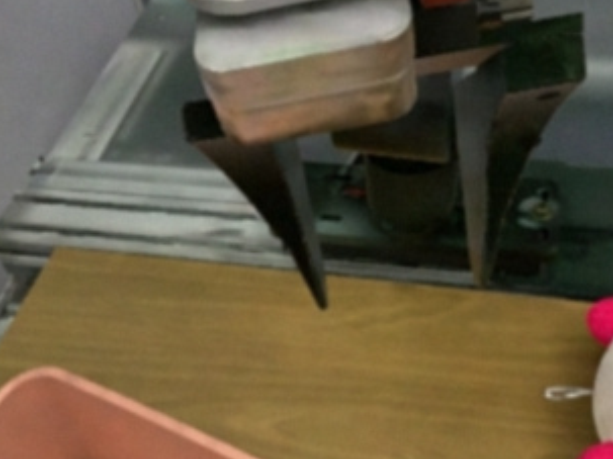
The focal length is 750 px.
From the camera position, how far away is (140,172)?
613 mm

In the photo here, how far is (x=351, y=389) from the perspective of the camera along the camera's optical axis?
45.6 cm

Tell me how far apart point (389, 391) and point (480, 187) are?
22.7cm

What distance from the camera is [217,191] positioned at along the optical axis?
0.588 m

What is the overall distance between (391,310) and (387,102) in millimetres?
360

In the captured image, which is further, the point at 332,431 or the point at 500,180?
the point at 332,431

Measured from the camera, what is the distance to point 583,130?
0.587 meters

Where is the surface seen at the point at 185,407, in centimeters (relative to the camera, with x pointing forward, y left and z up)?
(46.2, 7.3, -10.8)

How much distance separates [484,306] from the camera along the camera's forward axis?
485 mm

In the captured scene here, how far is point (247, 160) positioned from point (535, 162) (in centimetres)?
39.9

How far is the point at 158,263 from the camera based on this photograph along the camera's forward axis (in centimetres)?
54.5

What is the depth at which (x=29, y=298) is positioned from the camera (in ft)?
1.762

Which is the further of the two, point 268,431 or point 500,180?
point 268,431

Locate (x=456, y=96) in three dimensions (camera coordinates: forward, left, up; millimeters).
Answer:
(280, -57, 51)

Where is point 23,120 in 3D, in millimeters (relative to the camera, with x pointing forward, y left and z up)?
(603, 223, 86)

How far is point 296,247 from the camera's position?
10.21 inches

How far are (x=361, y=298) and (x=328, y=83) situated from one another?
0.373 m

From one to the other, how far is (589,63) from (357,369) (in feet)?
1.196

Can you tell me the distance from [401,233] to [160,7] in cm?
43.2

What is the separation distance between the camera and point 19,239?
0.581 meters
